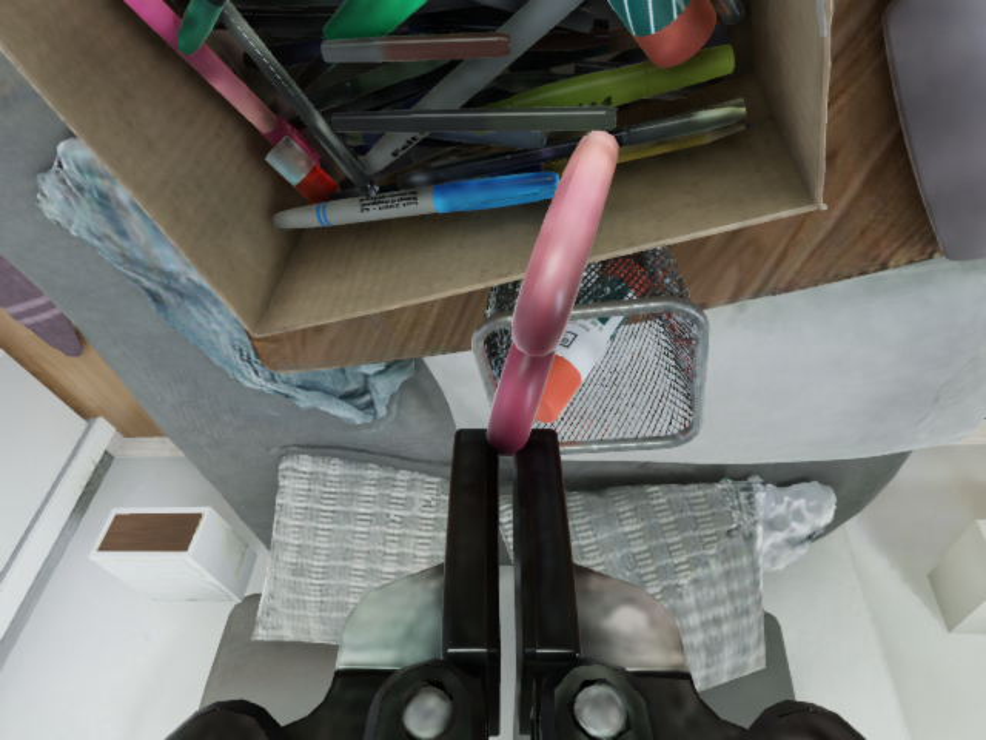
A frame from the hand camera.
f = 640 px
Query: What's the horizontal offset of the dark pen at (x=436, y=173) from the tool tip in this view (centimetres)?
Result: 2.5 to the left
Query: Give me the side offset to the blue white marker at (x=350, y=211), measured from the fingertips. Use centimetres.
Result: 6.6 to the left
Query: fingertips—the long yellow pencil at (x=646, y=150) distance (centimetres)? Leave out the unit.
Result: 18.7
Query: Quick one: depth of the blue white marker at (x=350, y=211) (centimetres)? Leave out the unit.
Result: 28.8
